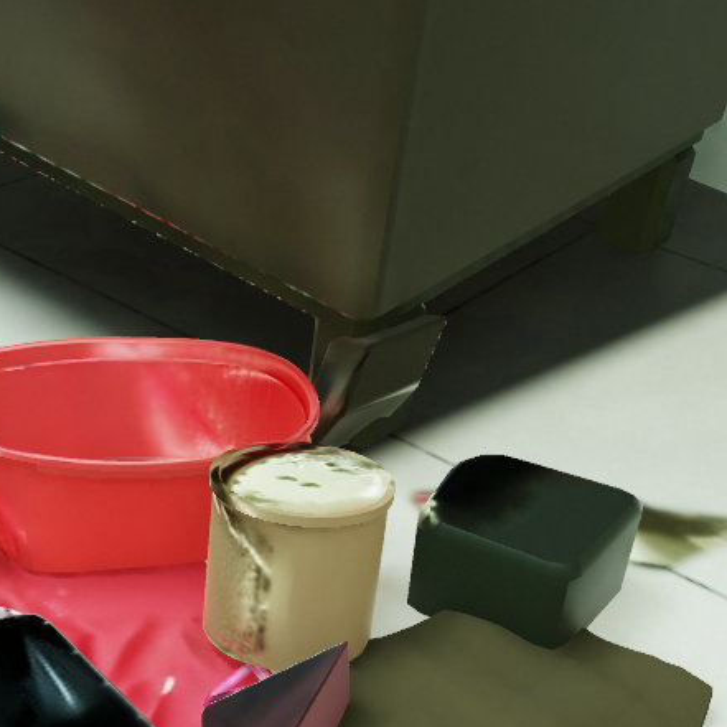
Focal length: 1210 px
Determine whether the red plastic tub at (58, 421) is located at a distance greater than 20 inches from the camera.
yep
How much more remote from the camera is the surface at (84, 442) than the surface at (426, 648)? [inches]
The surface at (84, 442) is farther by 4.7 inches.
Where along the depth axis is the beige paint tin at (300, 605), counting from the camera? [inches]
21.5 inches, roughly.
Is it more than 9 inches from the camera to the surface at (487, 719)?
yep
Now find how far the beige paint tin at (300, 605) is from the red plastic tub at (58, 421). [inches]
I'd say 8.3 inches.
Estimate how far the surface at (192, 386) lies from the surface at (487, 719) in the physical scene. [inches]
10.4 inches
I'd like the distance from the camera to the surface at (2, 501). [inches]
Depth: 23.7 inches.
